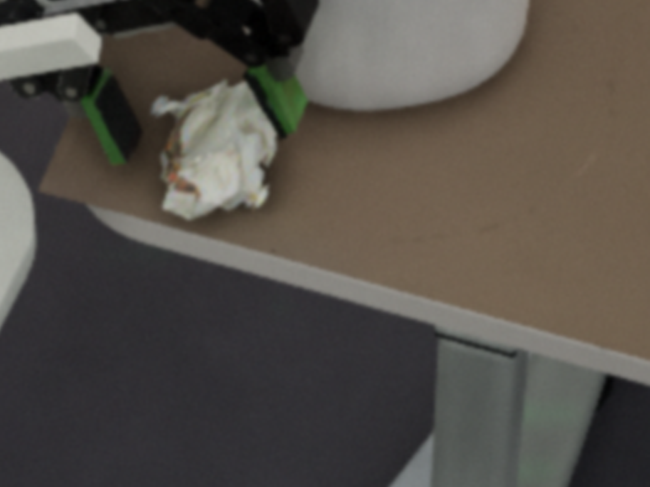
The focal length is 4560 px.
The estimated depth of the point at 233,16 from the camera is 1.9 m.
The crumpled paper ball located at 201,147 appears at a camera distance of 2.0 m.
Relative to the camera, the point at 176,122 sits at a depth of 2.0 m.
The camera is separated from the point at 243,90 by 2.0 m.
